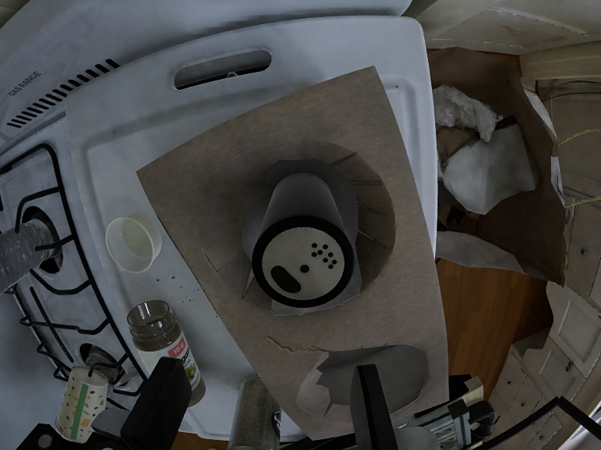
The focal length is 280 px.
1. Depth of pixel [16, 205] from the viewer? I need it in millimetres. Answer in JSON.
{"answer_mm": 253}
2. Check which of the stove grate near [42, 145] and the white paper near [469, 180] is farther from the camera. Answer in JSON.
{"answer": "white paper"}
3. Give me the depth of pixel [246, 215]. I need it in millimetres. Answer in JSON.
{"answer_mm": 188}
4. Find the depth of pixel [592, 283]. I need it in millimetres. Answer in JSON.
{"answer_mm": 775}
5. Calculate the distance from pixel [439, 148] to the white paper near [469, 180]. I need it in millimetres. Answer in JSON.
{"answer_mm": 67}
